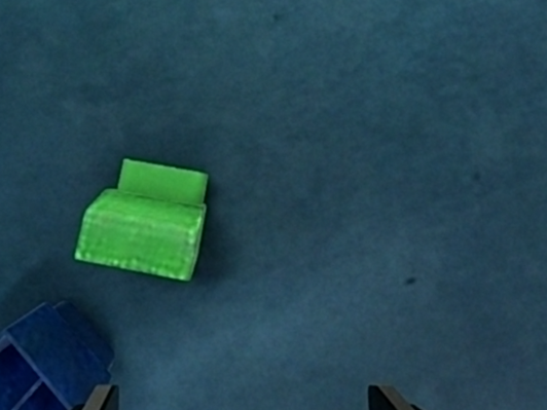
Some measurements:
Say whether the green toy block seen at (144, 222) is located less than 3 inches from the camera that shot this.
Nope

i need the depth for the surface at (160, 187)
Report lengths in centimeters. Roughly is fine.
Roughly 19 centimeters

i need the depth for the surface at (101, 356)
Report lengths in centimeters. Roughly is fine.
Roughly 20 centimeters

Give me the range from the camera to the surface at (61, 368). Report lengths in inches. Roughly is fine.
Roughly 6 inches

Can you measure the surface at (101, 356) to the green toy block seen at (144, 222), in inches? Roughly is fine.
Roughly 4 inches

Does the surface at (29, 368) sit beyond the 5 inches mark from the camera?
Yep

